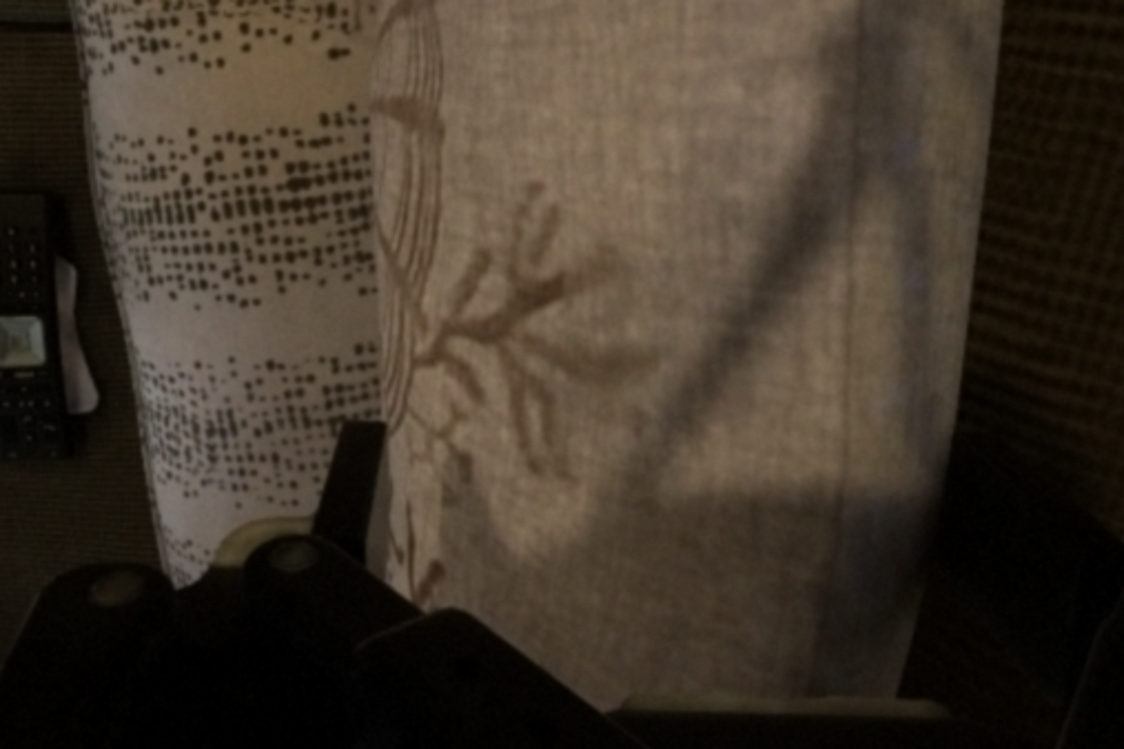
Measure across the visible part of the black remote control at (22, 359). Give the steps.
True size ≈ 19.4 cm
Endpoints: (8, 188), (31, 460)
Size in pixels = √((31 - 8)² + (460 - 188)²) = 273 px
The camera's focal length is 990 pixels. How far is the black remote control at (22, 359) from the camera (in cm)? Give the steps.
Distance from the camera = focal length × true size / size in pixels = 990 × 19.4 / 273 = 70.4 cm
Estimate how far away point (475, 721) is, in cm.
8.0
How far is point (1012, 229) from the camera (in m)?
0.258
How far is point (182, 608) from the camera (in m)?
0.111
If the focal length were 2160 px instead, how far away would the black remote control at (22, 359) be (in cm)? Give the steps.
Distance from the camera = focal length × true size / size in pixels = 2160 × 19.4 / 273 = 153.5 cm
